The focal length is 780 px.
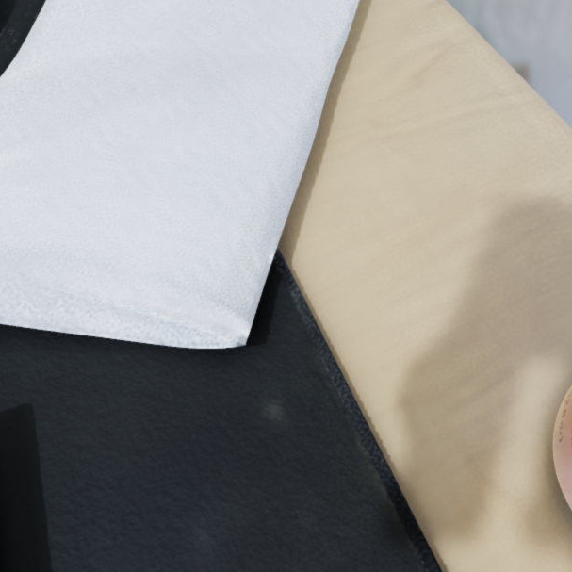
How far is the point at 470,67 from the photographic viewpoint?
0.328 meters

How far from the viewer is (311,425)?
0.780ft

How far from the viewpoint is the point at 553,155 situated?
29.8cm

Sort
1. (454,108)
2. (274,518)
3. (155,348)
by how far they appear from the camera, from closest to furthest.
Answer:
(274,518) < (155,348) < (454,108)

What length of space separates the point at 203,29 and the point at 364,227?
0.398 feet

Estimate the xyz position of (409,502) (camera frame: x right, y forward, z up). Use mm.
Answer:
(36, 228, -62)

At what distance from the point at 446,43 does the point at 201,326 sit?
179 mm

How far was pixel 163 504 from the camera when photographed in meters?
0.227

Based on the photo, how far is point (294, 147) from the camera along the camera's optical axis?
0.962 ft

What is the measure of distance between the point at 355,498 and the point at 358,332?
5.6 cm

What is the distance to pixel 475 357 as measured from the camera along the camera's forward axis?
252 millimetres

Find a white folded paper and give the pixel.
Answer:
(253,8)

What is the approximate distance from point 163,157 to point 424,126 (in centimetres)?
10.4

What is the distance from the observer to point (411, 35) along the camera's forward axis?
0.342 m

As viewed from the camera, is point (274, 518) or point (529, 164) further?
point (529, 164)

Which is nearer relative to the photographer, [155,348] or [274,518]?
[274,518]

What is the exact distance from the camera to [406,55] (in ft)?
1.097

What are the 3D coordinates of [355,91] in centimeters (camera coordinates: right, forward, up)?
(2.9, 32.3, 8.2)
